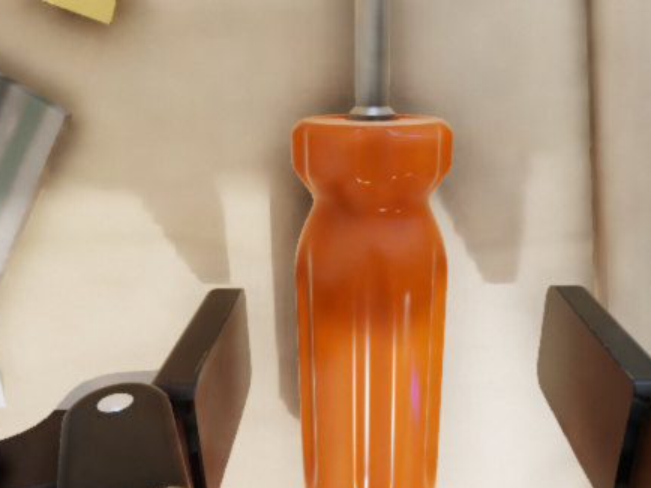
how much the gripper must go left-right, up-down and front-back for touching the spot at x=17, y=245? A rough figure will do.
left by 3 inches; up by 1 inch; forward by 1 inch
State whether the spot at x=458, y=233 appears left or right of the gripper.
right
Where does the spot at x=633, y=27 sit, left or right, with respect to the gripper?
right
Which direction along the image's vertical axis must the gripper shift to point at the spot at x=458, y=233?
up
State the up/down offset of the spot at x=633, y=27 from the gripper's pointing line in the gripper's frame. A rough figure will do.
up by 2 inches
